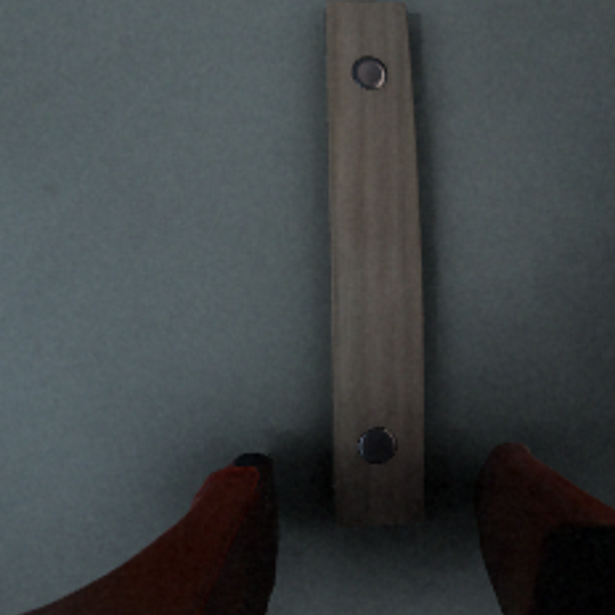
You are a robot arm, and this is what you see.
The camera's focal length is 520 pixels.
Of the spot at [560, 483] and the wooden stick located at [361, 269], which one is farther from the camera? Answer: wooden stick located at [361, 269]
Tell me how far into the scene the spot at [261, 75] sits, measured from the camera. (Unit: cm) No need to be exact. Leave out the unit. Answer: 10
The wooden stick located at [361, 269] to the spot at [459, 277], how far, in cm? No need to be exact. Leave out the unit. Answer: 2
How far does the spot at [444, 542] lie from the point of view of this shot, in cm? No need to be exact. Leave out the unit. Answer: 11
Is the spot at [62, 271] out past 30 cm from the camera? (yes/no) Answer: No.
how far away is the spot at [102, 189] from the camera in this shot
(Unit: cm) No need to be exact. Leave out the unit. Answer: 10
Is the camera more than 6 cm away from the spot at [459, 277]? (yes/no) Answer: Yes.
